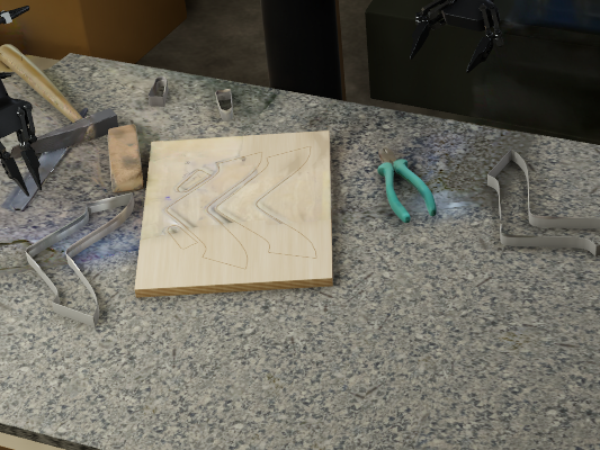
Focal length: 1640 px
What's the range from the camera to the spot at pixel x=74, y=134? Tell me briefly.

2.49 m or so.

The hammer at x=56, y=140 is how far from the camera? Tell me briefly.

2.48 m from the camera.

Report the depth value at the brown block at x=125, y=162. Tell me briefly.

2.41 m.

